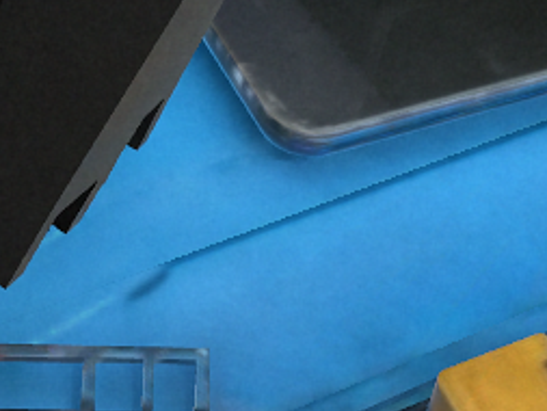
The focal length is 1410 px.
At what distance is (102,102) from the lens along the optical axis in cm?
16.7

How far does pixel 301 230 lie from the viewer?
0.26 m

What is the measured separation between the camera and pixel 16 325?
239 millimetres

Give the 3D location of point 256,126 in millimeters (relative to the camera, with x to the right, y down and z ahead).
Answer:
(-3, -15, 277)

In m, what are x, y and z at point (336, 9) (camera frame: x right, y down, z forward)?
(0.013, -0.040, 0.288)

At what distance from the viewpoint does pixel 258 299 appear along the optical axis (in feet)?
0.82

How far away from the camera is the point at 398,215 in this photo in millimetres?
266

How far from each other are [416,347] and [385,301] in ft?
0.03

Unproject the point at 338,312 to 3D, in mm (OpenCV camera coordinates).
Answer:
(11, 18, 250)

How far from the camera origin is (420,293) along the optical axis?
0.835 ft

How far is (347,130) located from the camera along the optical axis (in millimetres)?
266

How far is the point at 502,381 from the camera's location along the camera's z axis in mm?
213

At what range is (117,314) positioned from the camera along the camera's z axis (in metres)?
0.24
